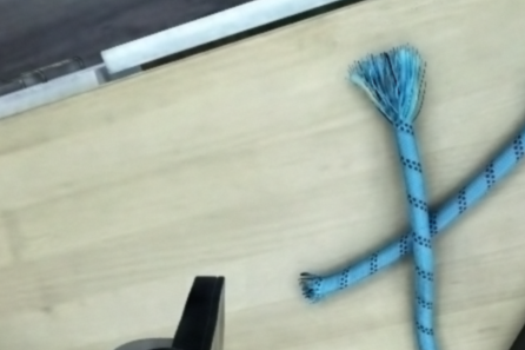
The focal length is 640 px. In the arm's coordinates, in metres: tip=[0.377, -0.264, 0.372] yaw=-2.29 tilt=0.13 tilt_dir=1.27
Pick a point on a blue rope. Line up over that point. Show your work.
Blue rope: pixel (400, 99)
Where the gripper would land: (378, 97)
Error right in the image ≈ 0.014 m
Error up in the image ≈ 0.002 m
Image right, in the arm's axes = (cos(yaw), sin(yaw)) = (cos(-2.29), sin(-2.29)) = (-0.659, -0.752)
Image up, in the arm's axes = (-sin(yaw), cos(yaw)) = (0.752, -0.659)
Move = error right × image right + error up × image up = 0.014 × (-0.659, -0.752) + 0.002 × (0.752, -0.659) = (-0.008, -0.012) m
Goal = tip + move = (0.377, -0.264) + (-0.008, -0.012) = (0.369, -0.276) m
Length of the move = √((-0.008)² + (-0.012)²) = 0.014 m
Lined up to begin with (within 0.02 m)? 0.014 < 0.02, so yes
